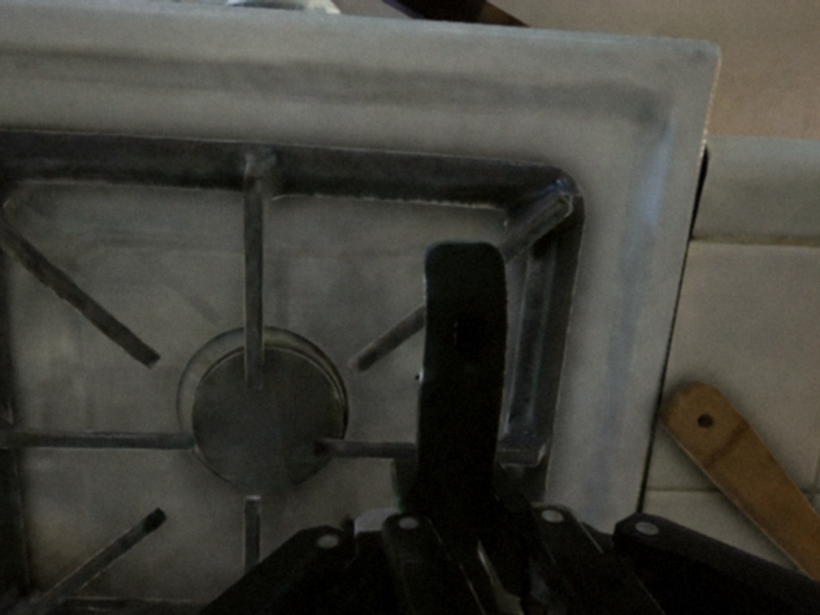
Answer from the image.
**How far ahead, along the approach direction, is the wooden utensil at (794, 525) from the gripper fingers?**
0.069 m

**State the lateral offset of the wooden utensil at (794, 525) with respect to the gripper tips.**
Right by 0.178 m

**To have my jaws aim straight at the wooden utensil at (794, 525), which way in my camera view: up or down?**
Down

